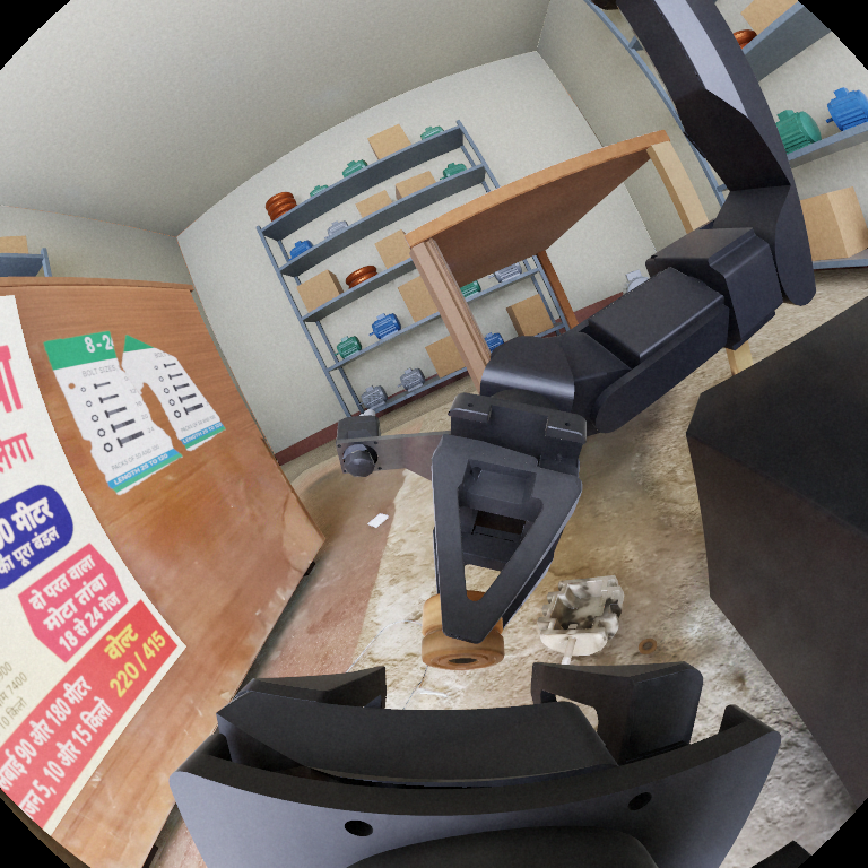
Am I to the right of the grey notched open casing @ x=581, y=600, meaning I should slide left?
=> no
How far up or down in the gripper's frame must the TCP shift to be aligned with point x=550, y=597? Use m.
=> Move 0.075 meters down.
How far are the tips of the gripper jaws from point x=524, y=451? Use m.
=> 0.111 meters in a straight line.
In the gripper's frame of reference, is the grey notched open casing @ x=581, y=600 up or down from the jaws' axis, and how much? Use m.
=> Shift 0.085 meters down.
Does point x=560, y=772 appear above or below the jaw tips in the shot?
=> In the shot, point x=560, y=772 is below the jaw tips.
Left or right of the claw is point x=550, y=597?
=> Right, that's it.
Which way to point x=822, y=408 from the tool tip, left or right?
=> From what I can see, right.
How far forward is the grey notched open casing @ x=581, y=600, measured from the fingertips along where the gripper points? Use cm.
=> 36.3 centimeters in the pointing direction.
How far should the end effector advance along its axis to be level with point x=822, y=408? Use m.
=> Around 0.048 meters to go.
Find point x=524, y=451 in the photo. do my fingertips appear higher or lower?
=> In the photo, the fingertips appear lower than point x=524, y=451.
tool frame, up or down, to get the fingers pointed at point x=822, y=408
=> It's up.
